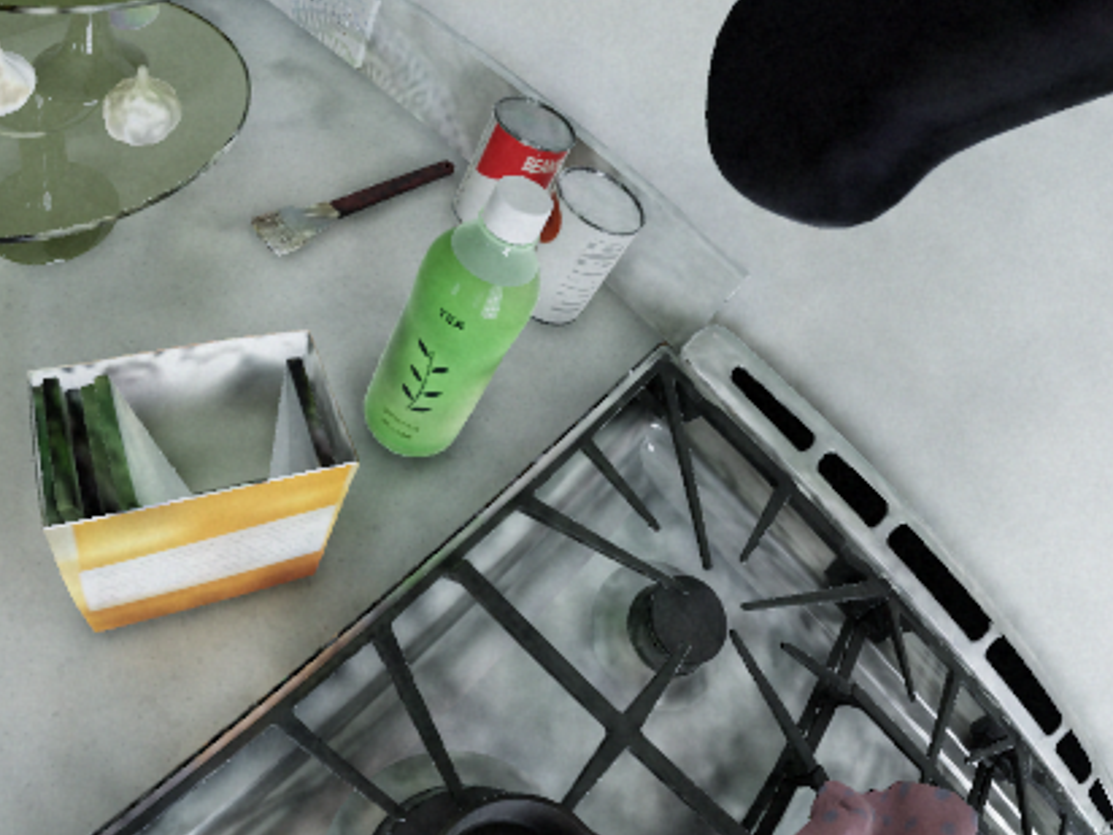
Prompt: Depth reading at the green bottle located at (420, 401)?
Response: 16.4 inches.

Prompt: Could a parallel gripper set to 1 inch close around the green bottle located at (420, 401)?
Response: Nope.

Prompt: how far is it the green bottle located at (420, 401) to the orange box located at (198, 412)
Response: 5.1 inches.

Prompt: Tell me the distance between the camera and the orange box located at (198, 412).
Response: 13.6 inches.

